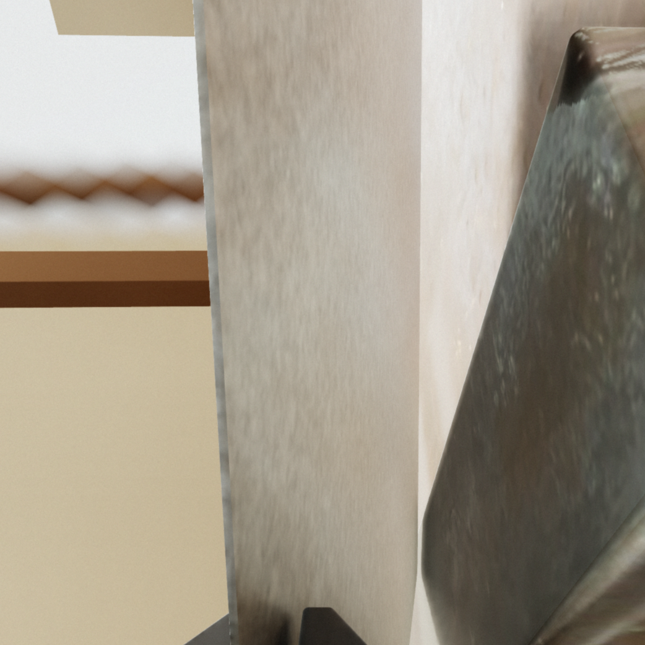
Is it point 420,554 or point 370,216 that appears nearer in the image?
point 370,216

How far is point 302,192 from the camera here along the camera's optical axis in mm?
106

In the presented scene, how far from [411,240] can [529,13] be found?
0.112 m

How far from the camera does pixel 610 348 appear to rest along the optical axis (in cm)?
17.2

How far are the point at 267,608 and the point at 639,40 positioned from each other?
16.4 centimetres

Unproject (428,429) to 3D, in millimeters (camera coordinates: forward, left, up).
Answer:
(590, -80, -81)

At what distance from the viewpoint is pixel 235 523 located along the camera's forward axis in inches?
3.10

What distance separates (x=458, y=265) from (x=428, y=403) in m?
0.145

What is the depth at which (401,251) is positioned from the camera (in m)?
0.272

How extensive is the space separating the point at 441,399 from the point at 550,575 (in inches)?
12.68

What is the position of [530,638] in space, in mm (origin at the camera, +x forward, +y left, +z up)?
(233, -62, -94)

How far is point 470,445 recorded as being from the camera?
0.307 metres

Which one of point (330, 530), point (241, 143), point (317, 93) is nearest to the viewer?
point (241, 143)

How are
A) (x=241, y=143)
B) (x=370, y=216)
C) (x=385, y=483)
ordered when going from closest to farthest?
(x=241, y=143) < (x=370, y=216) < (x=385, y=483)

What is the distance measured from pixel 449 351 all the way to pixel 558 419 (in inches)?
11.86

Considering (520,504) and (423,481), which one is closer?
(520,504)

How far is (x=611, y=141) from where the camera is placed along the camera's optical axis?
0.170 metres

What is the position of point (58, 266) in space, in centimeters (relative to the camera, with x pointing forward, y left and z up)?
(170.4, 57.5, 12.2)

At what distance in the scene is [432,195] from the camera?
560 mm

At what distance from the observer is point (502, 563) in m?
0.263

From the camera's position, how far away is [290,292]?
101 millimetres

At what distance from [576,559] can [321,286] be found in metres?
0.116
